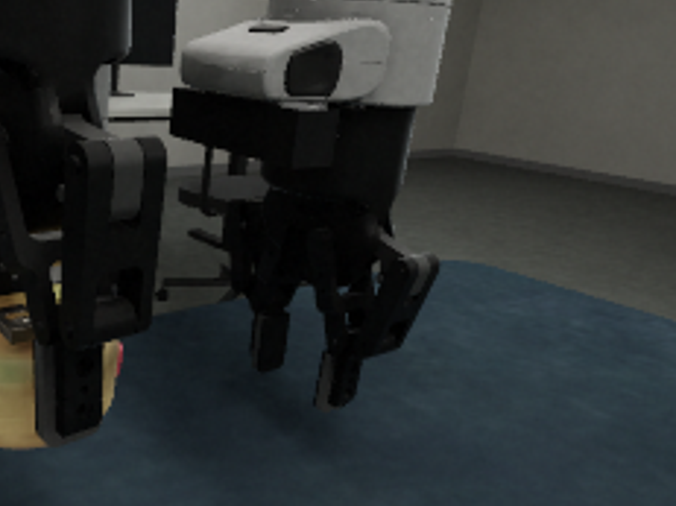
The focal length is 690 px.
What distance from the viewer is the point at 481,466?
1.416ft

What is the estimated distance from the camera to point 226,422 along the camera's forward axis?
42.0 centimetres

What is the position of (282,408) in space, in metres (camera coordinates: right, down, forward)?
(-0.042, 0.099, 0.452)

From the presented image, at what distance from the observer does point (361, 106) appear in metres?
0.353

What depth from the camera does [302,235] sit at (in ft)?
1.297

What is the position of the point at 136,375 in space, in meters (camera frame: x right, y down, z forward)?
(-0.141, 0.084, 0.455)

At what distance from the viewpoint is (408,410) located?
1.577ft

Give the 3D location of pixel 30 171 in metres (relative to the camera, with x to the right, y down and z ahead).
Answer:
(-0.088, -0.024, 0.183)

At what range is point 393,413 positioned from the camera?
0.473m

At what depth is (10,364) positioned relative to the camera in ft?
0.675

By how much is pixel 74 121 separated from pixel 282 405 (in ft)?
1.000

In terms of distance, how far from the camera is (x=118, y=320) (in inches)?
7.29

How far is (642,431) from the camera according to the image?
0.514 metres
